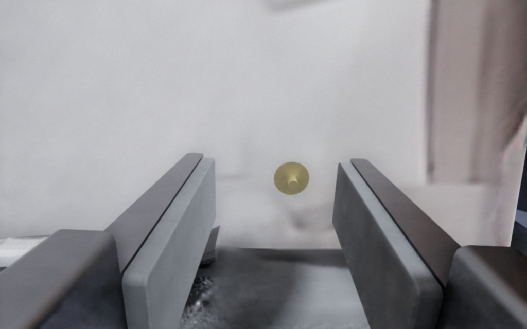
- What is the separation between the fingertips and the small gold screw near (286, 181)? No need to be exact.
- 2 cm.
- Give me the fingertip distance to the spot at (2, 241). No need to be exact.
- 9 cm.
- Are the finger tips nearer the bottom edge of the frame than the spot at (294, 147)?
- Yes.
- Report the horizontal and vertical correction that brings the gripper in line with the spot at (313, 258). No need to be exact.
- 1 cm to the right, 3 cm down.
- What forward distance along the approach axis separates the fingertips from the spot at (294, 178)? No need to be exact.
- 2 cm.
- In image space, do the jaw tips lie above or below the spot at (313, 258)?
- Above.
